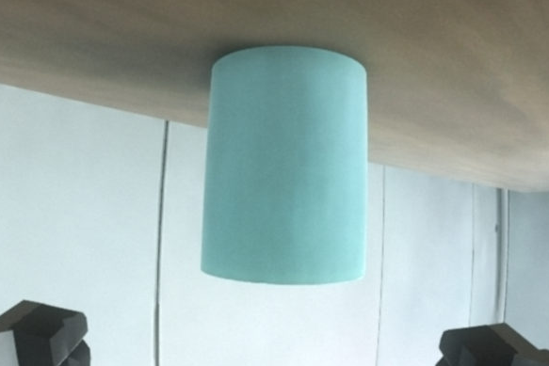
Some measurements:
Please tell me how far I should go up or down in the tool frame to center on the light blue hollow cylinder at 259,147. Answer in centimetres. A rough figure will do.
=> Up by 4 cm
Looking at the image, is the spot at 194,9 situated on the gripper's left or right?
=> Left
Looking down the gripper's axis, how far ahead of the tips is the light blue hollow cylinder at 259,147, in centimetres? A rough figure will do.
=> 6 cm
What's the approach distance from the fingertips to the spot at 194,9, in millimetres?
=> 38 mm
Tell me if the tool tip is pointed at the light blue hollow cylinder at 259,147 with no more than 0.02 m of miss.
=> No
